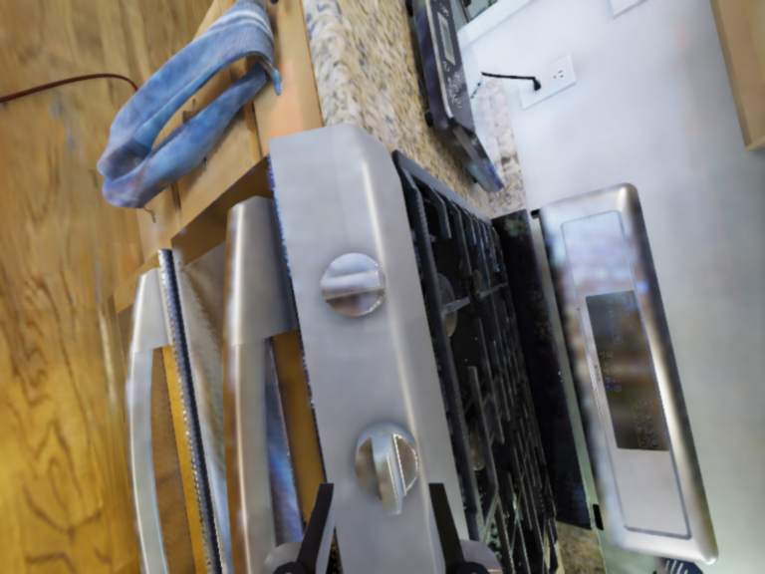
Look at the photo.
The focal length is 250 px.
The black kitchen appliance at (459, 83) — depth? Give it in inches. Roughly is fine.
About 15 in
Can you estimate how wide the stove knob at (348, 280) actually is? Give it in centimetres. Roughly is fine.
About 4 cm
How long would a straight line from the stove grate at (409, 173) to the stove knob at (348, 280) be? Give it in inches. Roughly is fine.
About 6 in
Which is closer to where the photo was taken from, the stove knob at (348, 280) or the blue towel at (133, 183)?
The stove knob
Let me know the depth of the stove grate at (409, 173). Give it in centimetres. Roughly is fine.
About 26 cm
